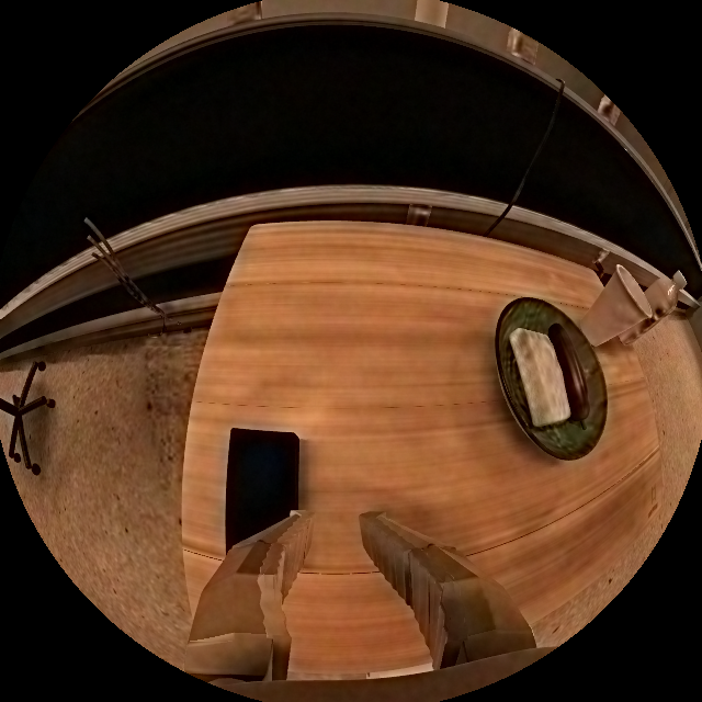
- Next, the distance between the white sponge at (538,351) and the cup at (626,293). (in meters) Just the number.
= 0.205
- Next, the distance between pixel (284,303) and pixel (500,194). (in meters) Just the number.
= 0.706
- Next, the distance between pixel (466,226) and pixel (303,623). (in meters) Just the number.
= 0.724
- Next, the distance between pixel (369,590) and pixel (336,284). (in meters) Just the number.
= 0.335
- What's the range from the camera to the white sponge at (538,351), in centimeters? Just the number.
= 21.8
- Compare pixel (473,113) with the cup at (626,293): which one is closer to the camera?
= cup at (626,293)
